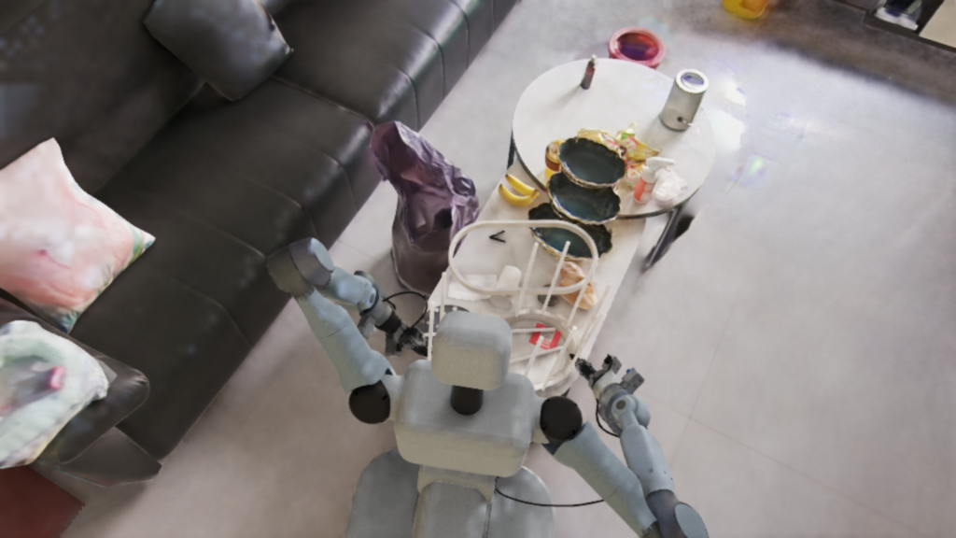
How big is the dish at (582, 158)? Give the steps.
Real size ≈ 20.3 cm
Edges: (557, 148), (625, 176)
Size in pixels = sqrt((625 - 557)^2 + (176 - 148)^2) = 74 px
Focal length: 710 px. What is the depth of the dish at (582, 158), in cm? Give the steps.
Depth = focal length * real size / size in pixels = 710 * 20.3 / 74 = 194.8 cm
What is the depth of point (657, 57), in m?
2.843
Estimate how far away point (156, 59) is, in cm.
233.1
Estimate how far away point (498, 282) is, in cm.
210.3
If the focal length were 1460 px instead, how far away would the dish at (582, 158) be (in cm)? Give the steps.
Depth = focal length * real size / size in pixels = 1460 * 20.3 / 74 = 400.5 cm
